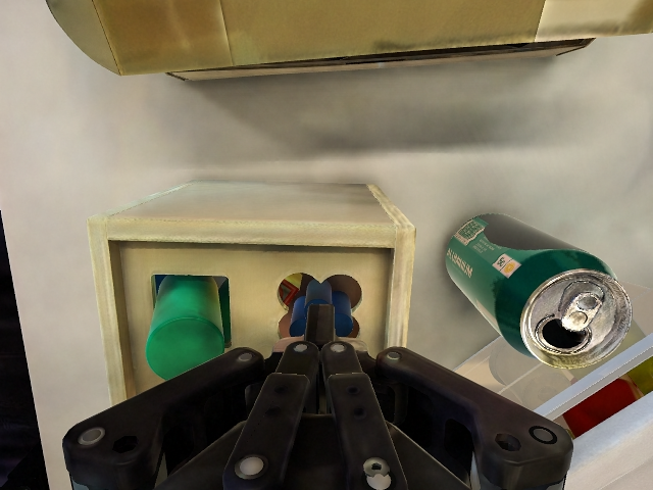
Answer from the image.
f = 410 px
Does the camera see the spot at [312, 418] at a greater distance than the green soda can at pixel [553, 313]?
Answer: No.
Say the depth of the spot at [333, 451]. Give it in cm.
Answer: Maybe 9.7 cm.
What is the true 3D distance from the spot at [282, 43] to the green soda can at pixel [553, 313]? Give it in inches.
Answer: The distance is about 7.2 in.
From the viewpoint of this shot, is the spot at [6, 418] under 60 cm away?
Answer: No.
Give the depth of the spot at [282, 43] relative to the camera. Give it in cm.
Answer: Approximately 18.4 cm.
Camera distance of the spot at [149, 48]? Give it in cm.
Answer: Close to 18.5 cm.
